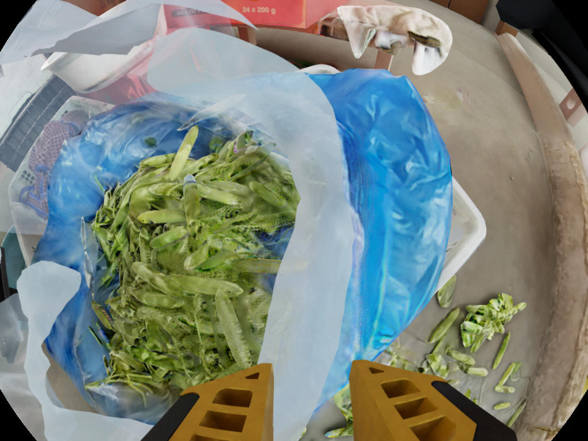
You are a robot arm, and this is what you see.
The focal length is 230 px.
need distance the pea pod at (190, 186) to point (421, 119)
Give it in m. Digits only.
0.222
depth of the pea pod at (190, 186)
Give it in m. Digits only.
0.188
I want the one farther from the camera, point (231, 345) or point (447, 215).
point (447, 215)
0.1 m: is point (256, 296) farther than that from the camera?
yes
Give the 3D distance separating point (231, 345) and point (179, 328). Give it in m. Digits only.
0.057
How far off is point (359, 220) from whoever took this picture? Give it in m. Digits only.
0.180
How far off is point (244, 177) from whoever took this picture? Give it in m. Digits only.
0.243
Give the depth of point (179, 328) relative to the camera. Give it in m. Digits only.
0.166
